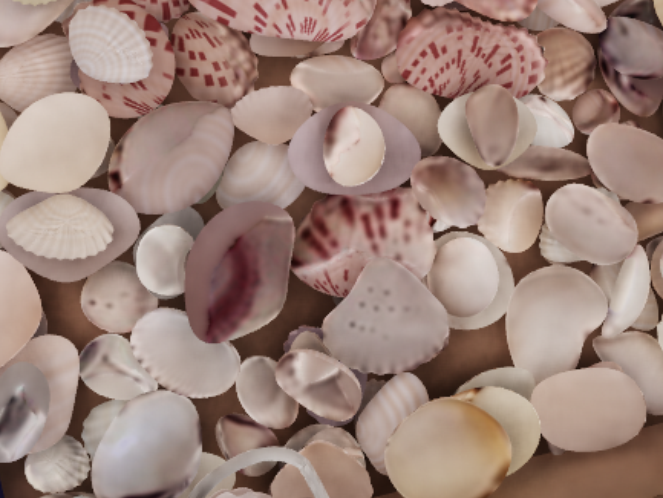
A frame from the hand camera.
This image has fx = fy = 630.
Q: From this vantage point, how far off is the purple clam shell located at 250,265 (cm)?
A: ~17.1 cm
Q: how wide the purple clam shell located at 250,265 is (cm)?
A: ~2.7 cm
